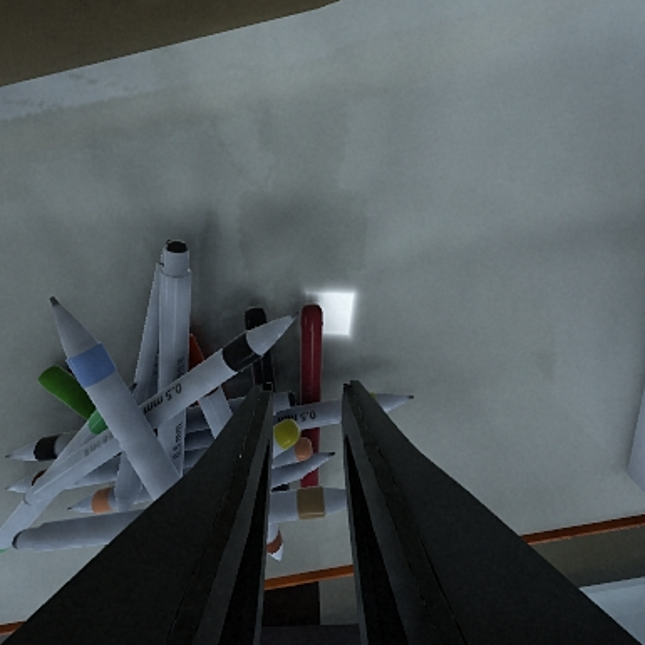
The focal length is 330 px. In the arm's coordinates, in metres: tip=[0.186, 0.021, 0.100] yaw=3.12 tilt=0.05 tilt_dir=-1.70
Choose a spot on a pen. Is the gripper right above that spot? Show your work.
Pen: at (309, 324)
Where the gripper would land: (305, 323)
Offset right in the image ≈ 0.002 m
Offset up in the image ≈ 0.000 m
Image right, in the arm's axes = (cos(yaw), sin(yaw)) = (cos(3.12), sin(3.12)) = (-1.000, 0.022)
Image up, in the arm's axes = (-sin(yaw), cos(yaw)) = (-0.022, -1.000)
Move = offset right * image right + offset up * image up = 0.002 * (-1.000, 0.022) + 0.000 * (-0.022, -1.000) = (-0.002, 0.000) m
Target = tip + move = (0.186, 0.021) + (-0.002, 0.000) = (0.184, 0.021) m
Distance to move = sqrt((-0.002)^2 + 0.000^2) = 0.002 m
Lined up (within 0.02 m)? 0.002 < 0.02, so yes
